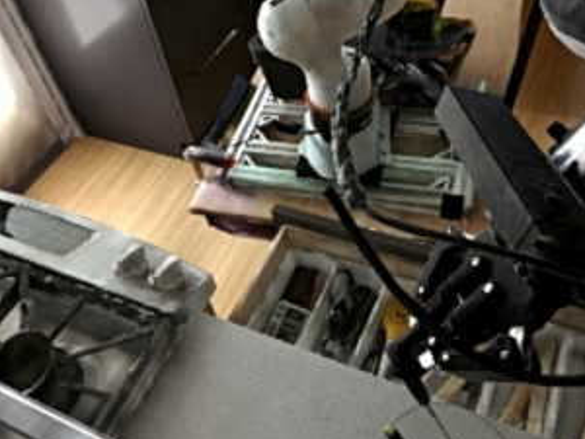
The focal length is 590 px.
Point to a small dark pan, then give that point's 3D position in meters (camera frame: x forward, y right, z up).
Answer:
[34,352], at (0.805, -0.355, -0.182)

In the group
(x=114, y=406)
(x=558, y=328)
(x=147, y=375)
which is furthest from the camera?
(x=558, y=328)

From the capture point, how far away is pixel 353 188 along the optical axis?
0.895ft

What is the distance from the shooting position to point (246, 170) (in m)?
1.23

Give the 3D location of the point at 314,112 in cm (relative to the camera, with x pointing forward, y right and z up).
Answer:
(104.9, 3.9, 19.0)

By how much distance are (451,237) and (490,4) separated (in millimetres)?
1491

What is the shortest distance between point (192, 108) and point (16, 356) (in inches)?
61.43

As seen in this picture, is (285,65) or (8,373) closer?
(8,373)

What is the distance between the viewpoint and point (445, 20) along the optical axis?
1190 millimetres

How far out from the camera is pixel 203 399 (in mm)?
783

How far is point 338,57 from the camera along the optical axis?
37.39 inches

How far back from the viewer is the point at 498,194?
11.57 inches

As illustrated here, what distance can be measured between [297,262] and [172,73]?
4.043 ft

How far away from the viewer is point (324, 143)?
1.11 meters

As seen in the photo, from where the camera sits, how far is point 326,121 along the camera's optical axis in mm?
1064

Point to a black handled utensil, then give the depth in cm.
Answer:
(422, 395), 46.1 cm

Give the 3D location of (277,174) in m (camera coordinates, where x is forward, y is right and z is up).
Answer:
(1.219, -0.031, 0.093)

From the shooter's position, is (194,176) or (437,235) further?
(194,176)

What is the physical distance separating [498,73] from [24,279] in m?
1.09
